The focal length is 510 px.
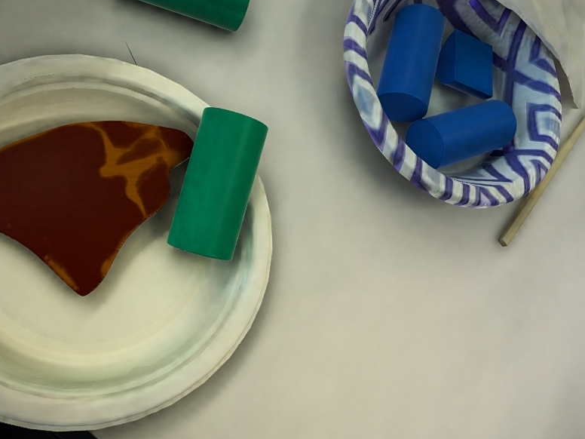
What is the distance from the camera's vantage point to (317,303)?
0.256 metres

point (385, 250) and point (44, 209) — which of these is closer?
point (44, 209)

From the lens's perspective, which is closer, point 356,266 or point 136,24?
point 136,24

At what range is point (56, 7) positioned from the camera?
8.98 inches

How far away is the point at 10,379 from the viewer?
18.2cm

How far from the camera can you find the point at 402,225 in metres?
0.288

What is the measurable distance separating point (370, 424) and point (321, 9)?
22.8 cm

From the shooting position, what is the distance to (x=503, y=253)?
31.7 centimetres

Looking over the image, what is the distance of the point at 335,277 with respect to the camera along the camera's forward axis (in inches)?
10.35

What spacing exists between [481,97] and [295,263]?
0.159 metres

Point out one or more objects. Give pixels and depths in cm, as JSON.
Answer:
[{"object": "toy steak", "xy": [109, 184], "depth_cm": 20.9}, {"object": "wooden chopstick", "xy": [516, 219], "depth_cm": 32.0}, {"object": "green cylinder", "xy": [200, 207], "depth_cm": 20.6}, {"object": "blue cylinder", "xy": [482, 130], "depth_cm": 28.4}, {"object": "small blue block", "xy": [472, 76], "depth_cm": 30.4}]

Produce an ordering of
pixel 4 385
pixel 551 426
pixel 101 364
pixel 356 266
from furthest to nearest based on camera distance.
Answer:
pixel 551 426 > pixel 356 266 > pixel 101 364 > pixel 4 385

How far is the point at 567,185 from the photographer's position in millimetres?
354

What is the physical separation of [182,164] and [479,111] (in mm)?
170

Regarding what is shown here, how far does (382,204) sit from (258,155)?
9.5cm

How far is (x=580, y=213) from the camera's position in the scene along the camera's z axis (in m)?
0.354

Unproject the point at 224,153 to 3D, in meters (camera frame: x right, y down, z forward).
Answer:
(-0.028, -0.027, 0.207)

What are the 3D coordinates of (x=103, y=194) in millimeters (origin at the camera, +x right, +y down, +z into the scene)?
(-78, -10, 208)
